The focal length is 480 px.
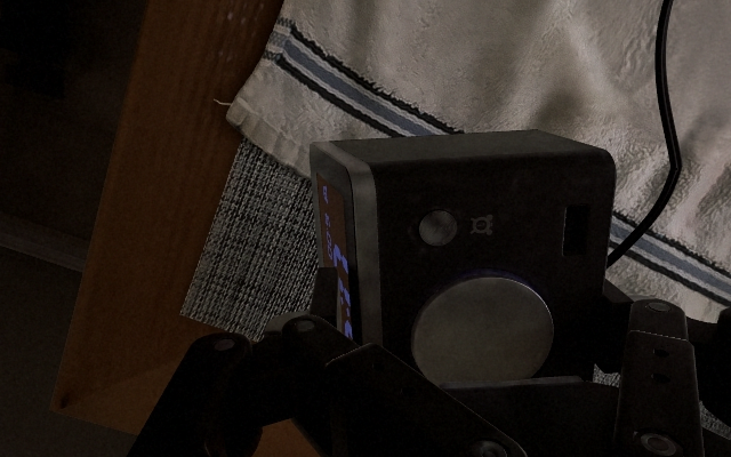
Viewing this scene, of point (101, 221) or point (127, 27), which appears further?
point (127, 27)

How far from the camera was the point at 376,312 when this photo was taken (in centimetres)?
13.0

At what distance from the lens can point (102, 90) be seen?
80.4 cm

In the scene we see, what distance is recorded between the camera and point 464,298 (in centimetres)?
12.6

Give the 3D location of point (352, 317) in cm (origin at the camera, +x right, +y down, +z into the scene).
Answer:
(-0.4, 2.6, 14.0)

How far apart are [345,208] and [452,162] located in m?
0.031

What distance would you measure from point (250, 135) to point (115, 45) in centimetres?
71.8

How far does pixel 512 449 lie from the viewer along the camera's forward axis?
0.071 m

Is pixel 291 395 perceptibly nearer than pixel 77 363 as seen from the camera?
Yes

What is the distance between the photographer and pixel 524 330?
130mm

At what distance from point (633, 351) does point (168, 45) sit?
209 mm

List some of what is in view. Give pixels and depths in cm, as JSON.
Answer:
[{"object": "black clock power cord", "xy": [664, 25], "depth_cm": 14.3}]

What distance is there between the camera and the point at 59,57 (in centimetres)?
72.3

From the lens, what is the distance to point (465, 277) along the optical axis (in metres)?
0.127

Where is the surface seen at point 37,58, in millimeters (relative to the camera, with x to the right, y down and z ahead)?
(-472, -244, 684)

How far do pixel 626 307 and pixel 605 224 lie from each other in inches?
0.90

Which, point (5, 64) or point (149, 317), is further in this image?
point (5, 64)

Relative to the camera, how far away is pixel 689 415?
76 mm
